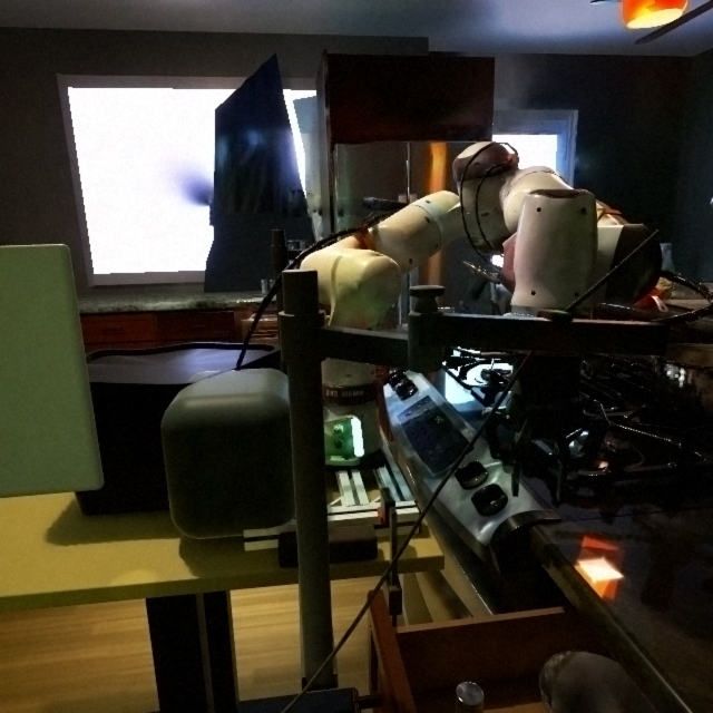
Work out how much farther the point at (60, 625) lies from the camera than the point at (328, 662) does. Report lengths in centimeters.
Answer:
127.4 cm
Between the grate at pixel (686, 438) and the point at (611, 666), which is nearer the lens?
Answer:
the point at (611, 666)
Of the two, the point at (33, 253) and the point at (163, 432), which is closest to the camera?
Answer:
the point at (33, 253)
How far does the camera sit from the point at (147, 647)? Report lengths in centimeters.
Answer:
166.2 cm
